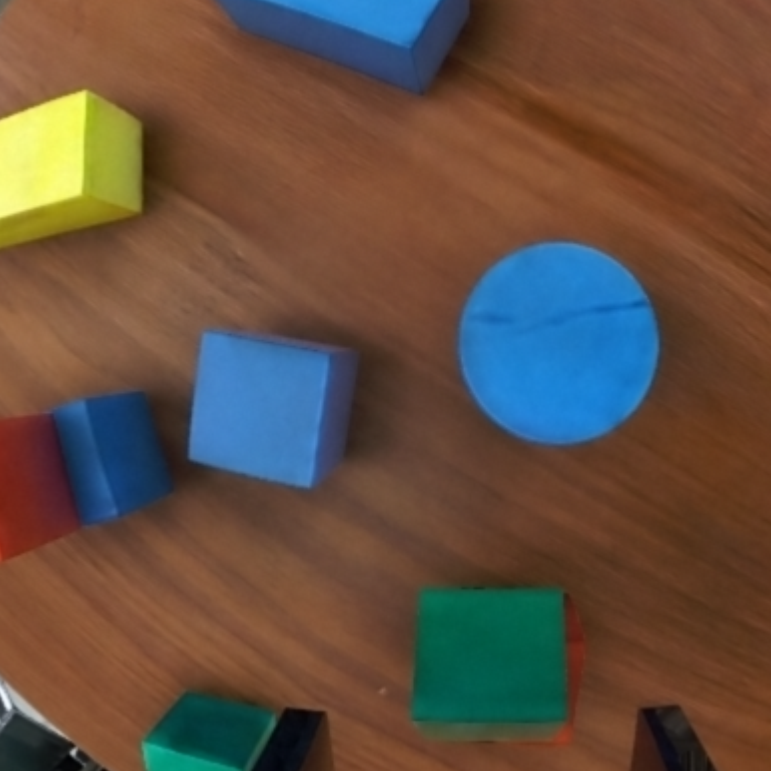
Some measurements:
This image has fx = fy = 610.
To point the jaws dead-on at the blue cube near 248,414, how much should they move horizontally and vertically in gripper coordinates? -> 0.048 metres to the left, 0.059 metres up
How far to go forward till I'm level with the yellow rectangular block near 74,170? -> 0.025 metres
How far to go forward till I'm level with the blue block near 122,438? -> 0.037 metres
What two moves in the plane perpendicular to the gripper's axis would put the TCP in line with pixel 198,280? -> 0.075 metres to the left, 0.090 metres up
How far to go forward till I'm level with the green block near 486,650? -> 0.015 metres
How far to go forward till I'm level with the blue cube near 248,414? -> 0.025 metres
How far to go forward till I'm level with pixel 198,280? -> 0.055 metres
